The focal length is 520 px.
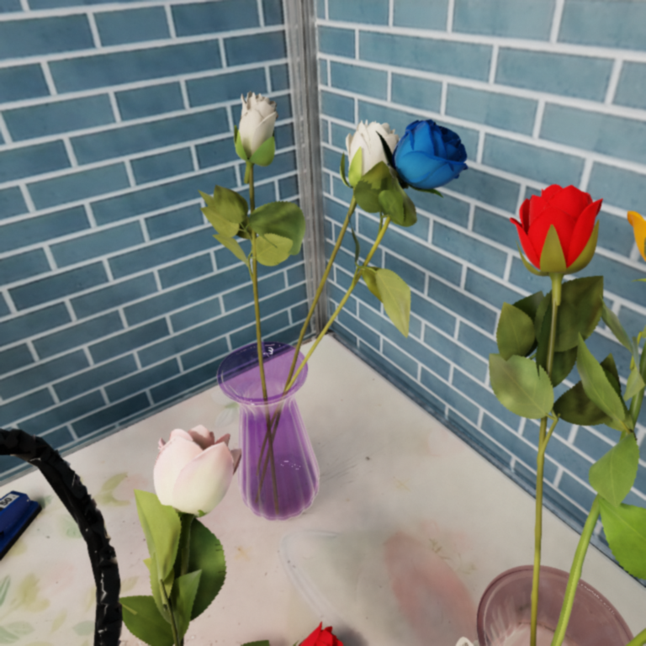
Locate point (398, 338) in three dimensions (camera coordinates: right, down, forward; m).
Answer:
(0.121, 0.025, 0.831)

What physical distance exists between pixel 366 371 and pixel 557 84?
52.2 cm

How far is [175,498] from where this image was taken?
13.73 inches

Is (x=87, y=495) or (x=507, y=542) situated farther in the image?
(x=507, y=542)

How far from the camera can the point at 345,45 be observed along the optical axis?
0.674 metres

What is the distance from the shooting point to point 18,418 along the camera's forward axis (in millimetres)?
745

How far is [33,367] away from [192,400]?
23.2cm

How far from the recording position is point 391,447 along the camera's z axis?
2.409 feet

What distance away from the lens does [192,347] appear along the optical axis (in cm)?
86.8

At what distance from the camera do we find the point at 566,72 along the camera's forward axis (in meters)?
0.452

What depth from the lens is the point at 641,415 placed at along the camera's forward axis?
517 mm

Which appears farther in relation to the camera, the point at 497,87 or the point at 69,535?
the point at 69,535

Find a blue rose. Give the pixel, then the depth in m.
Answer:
(420, 158), 0.374 m

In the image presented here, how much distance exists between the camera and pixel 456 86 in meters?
0.555

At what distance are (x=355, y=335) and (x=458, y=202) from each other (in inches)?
14.85

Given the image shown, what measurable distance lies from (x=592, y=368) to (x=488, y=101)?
32.8 cm

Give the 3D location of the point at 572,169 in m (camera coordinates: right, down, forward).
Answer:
(0.232, -0.143, 0.481)

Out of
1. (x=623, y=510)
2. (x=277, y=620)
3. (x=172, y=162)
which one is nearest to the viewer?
(x=623, y=510)
